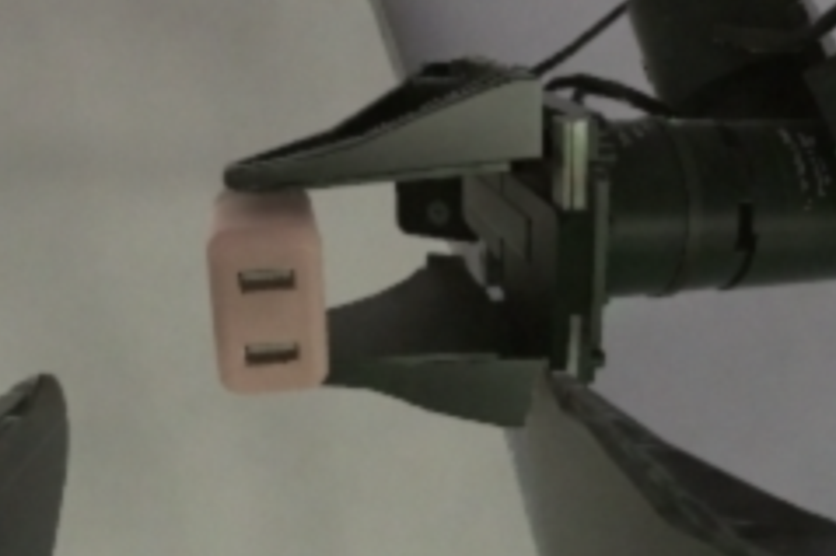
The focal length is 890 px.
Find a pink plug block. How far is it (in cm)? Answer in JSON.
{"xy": [250, 281], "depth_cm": 20.6}
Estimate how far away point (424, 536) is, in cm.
49.9
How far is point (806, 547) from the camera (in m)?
0.068
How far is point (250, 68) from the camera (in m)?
0.538
